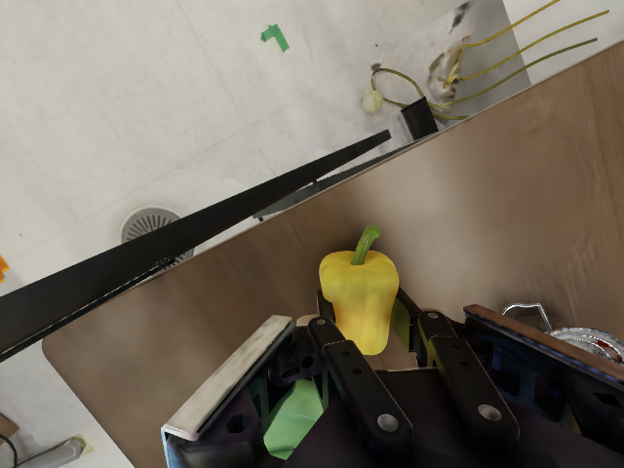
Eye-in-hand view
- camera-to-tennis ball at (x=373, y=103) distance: 78.3 cm
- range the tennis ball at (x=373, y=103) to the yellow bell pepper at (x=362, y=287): 77.0 cm
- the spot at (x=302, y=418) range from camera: 20.4 cm
